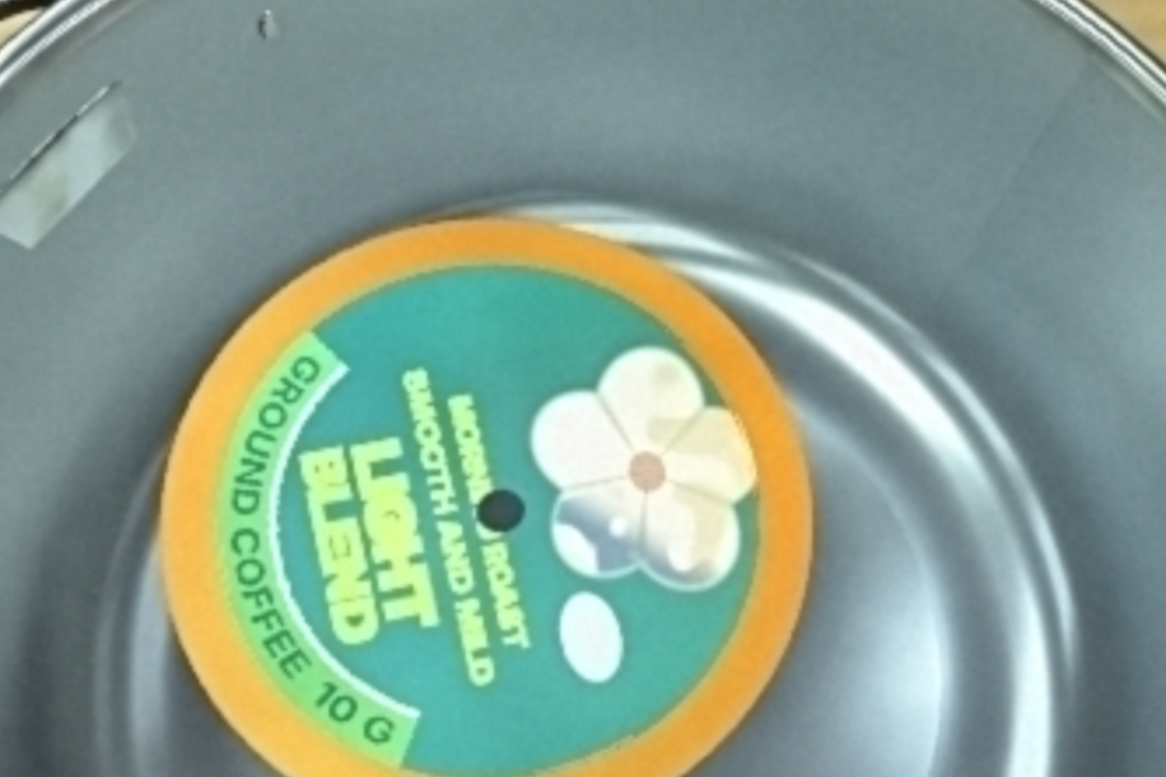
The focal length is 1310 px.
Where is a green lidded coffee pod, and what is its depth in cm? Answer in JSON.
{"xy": [397, 439], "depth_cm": 10.5}
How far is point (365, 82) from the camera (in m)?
0.128
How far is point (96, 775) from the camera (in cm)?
13.4
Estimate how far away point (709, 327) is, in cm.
10.9
